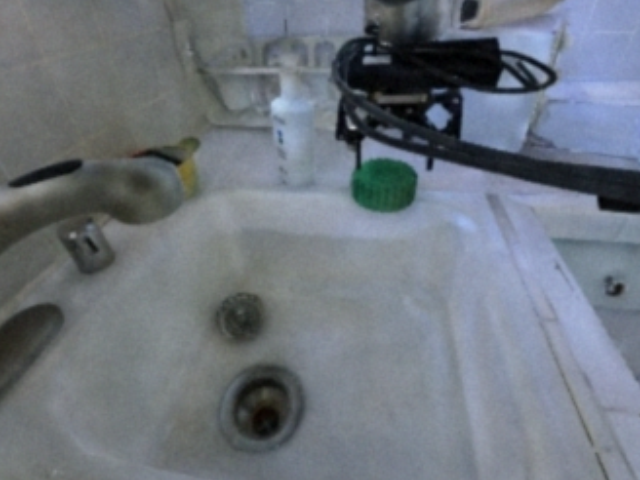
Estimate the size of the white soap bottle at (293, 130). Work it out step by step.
Physical size: about 14.3 cm
Edges: (292, 97), (295, 187)
Apparent size = sqrt((295 - 292)^2 + (187 - 97)^2) = 90 px
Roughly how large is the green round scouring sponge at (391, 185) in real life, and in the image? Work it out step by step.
Physical size: about 9.1 cm
Edges: (351, 185), (415, 185)
Apparent size = 415 - 351 = 64 px
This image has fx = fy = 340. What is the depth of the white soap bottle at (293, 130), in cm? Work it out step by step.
Distance from the camera = focal length * physical size / apparent size = 340 * 14.3 / 90 = 54.0 cm
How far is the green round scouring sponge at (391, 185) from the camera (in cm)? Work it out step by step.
Distance from the camera = focal length * physical size / apparent size = 340 * 9.1 / 64 = 48.3 cm
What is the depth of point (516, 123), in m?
0.553
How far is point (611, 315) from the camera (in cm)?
58.2
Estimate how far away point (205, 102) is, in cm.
80.2
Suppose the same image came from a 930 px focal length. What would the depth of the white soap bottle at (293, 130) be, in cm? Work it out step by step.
Distance from the camera = focal length * physical size / apparent size = 930 * 14.3 / 90 = 147.8 cm
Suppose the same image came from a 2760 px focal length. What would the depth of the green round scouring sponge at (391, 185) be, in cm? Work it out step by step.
Distance from the camera = focal length * physical size / apparent size = 2760 * 9.1 / 64 = 392.4 cm
